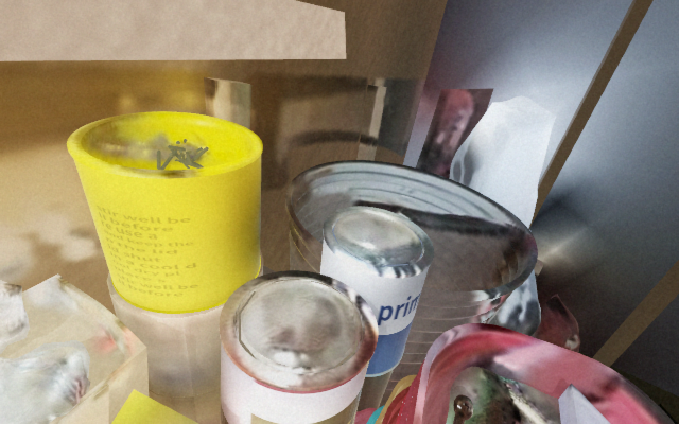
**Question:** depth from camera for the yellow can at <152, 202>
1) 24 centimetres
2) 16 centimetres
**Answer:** 1

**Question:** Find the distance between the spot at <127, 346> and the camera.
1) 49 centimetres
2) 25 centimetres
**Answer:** 2

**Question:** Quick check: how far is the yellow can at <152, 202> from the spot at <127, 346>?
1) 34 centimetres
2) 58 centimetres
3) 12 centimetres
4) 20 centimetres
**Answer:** 3

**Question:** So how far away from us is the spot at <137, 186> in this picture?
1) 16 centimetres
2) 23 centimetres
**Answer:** 2

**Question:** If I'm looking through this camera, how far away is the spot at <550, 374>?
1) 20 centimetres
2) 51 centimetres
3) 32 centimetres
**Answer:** 1

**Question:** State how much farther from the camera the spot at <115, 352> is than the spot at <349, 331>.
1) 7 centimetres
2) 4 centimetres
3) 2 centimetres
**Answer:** 2

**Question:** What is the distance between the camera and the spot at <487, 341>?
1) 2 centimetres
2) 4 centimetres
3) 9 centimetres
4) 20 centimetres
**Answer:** 4

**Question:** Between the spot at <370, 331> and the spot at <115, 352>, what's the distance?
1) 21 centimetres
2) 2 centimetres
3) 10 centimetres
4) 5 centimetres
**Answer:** 1

